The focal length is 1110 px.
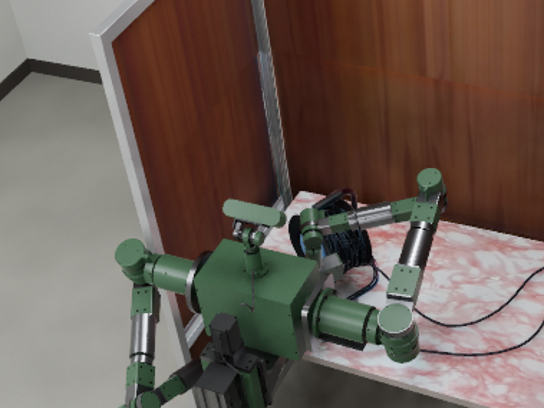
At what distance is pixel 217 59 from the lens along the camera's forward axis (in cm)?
315.2

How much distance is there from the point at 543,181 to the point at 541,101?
0.948ft

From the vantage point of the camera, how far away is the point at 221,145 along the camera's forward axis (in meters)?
3.28

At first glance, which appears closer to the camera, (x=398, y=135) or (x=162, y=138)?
(x=162, y=138)

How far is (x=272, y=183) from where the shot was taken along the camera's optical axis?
11.993 feet

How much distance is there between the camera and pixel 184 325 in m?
3.30

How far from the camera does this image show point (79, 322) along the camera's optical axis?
14.402 feet

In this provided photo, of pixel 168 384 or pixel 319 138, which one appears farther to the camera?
pixel 319 138

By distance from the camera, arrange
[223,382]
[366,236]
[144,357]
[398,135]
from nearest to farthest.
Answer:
[223,382] → [144,357] → [366,236] → [398,135]

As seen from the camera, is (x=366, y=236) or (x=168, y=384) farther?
(x=366, y=236)

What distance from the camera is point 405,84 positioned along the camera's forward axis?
3228mm

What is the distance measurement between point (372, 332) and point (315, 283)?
20.7 cm

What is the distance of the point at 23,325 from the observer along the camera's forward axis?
4417mm

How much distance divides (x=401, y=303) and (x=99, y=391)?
179.9 centimetres

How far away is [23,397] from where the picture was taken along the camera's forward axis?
4.12 meters

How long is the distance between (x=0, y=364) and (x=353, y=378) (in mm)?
1372

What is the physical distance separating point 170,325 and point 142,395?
0.47 meters

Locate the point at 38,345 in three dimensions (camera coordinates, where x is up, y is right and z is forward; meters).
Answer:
(-0.555, -0.918, 4.320)

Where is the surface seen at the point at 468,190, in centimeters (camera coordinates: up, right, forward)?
(4.2, 59.7, 338.9)

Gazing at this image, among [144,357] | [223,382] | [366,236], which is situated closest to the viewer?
[223,382]

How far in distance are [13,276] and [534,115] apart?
2.46 meters

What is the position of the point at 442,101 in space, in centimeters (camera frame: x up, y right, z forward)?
(29.6, 49.2, 320.9)

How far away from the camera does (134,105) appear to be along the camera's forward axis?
2808 mm
